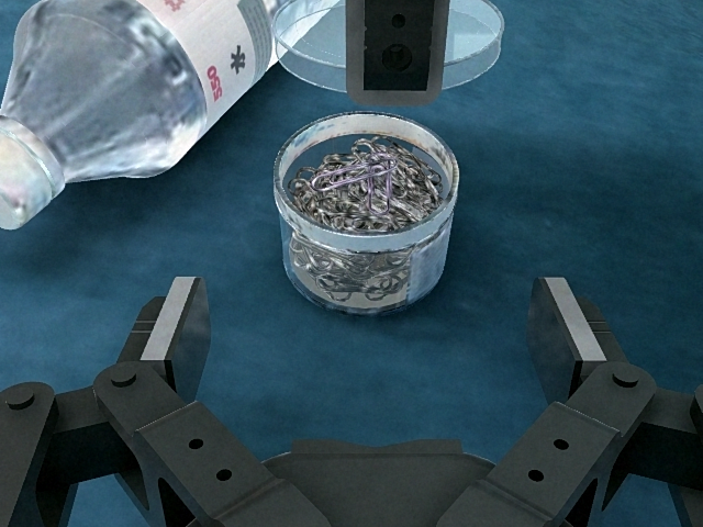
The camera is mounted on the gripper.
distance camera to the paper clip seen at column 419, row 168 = 22.5 centimetres
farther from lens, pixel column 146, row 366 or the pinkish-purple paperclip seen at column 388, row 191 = The pinkish-purple paperclip seen at column 388, row 191
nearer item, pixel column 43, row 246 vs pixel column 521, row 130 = Pixel column 43, row 246
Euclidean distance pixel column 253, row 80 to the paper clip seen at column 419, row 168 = 9.2 centimetres
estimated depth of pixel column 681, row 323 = 22.7 centimetres
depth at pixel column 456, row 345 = 22.1 centimetres
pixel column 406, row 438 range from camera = 20.0 centimetres
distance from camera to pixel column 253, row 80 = 27.9 centimetres
